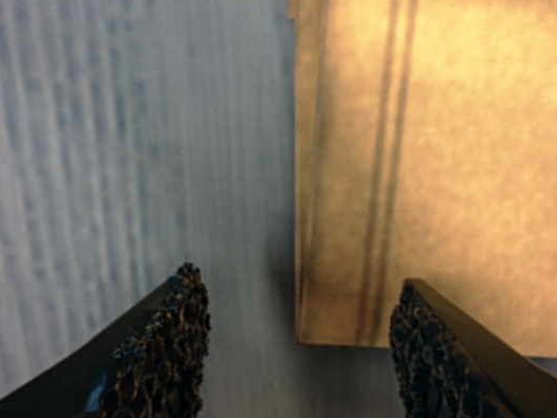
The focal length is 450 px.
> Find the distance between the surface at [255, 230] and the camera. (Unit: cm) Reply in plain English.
Relative to the camera, the surface at [255, 230] sits at a depth of 12 centimetres.
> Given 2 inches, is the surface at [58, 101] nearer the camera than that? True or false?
False
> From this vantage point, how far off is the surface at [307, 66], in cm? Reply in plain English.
The estimated depth of the surface at [307, 66] from the camera is 11 centimetres.
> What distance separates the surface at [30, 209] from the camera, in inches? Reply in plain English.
The depth of the surface at [30, 209] is 5 inches.
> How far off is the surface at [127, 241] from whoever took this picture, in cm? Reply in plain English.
The distance between the lens and the surface at [127, 241] is 12 centimetres.
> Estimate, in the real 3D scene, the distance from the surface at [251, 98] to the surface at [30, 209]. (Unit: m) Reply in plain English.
Taking depth into account, the surface at [251, 98] and the surface at [30, 209] are 0.06 metres apart.
